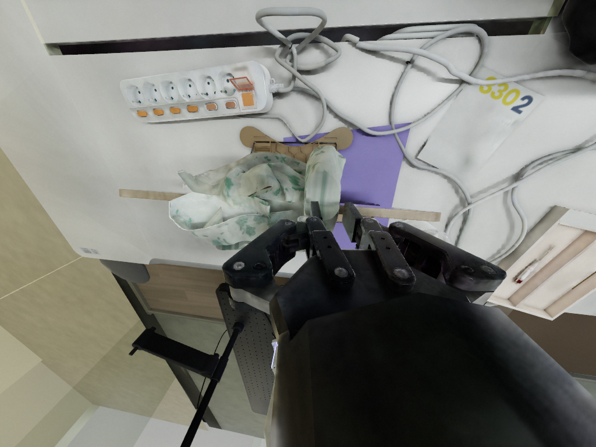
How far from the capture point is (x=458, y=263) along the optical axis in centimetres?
8.8

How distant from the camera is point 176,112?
0.37m

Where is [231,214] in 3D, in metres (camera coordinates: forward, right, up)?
(0.206, -0.077, 0.010)

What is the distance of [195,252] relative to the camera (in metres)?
0.61

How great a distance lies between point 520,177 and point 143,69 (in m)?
0.82

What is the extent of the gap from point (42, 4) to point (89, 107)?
0.17 meters

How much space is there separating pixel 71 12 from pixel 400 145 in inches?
27.83

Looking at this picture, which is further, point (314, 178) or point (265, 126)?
point (265, 126)

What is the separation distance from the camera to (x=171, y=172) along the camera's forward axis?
0.48 m

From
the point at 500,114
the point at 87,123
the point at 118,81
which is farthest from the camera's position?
the point at 87,123

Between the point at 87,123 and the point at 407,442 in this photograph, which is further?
the point at 87,123

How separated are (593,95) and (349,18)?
17.14 inches

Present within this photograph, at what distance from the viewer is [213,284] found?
177.9 centimetres

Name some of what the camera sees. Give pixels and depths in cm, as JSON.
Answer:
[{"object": "white cable", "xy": [392, 131], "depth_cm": 34.9}, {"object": "white packet", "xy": [472, 107], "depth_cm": 33.0}, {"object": "white power strip", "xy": [209, 84], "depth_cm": 34.8}]

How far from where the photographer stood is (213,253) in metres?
0.60

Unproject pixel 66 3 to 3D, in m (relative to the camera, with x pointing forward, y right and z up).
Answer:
(0.344, -0.449, 0.427)

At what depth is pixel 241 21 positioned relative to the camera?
322mm

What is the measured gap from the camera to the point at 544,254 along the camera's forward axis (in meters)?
0.43
